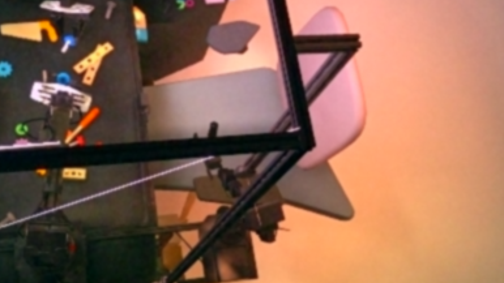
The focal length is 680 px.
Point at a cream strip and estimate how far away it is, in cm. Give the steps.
Location: (85, 61)
Endpoints: (75, 70), (110, 45)
Size in pixels = √((110 - 75)² + (70 - 45)²) = 43 px
Real size ≈ 14.9 cm
Depth = focal length · real size / size in pixels = 680 · 14.9 / 43 = 235.6 cm
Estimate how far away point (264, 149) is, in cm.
85.4
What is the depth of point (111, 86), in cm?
222.5
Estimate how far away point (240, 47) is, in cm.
259.3
